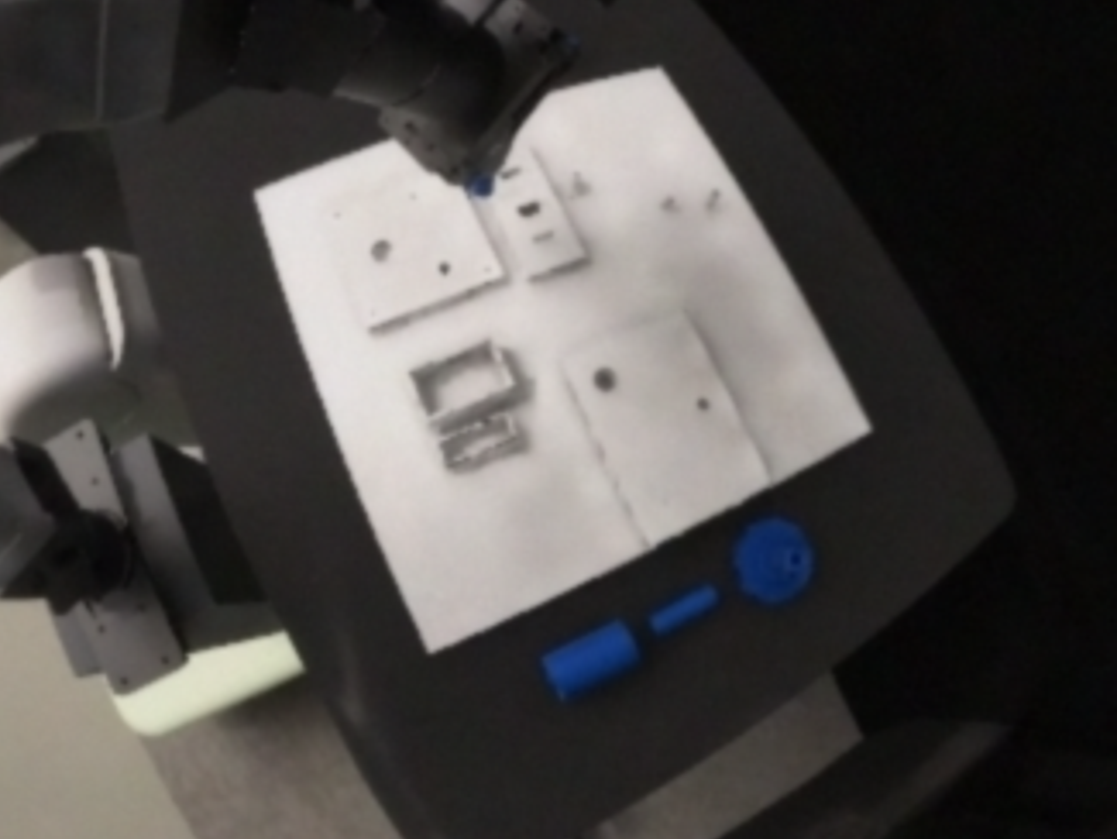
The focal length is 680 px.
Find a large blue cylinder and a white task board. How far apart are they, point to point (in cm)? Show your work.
Large blue cylinder: at (572, 672), depth ≈ 41.6 cm
White task board: at (565, 441), depth ≈ 47.9 cm
Gap across the image ≈ 14.7 cm
Depth gap = 47.9 − 41.6 = 6.3 cm
Straight-line distance = √(gap across the image² + depth gap²) = √(14.7² + 6.3²) = 16.0 cm
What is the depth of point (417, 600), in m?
0.436
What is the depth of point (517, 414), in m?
0.478
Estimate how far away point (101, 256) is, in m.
0.473
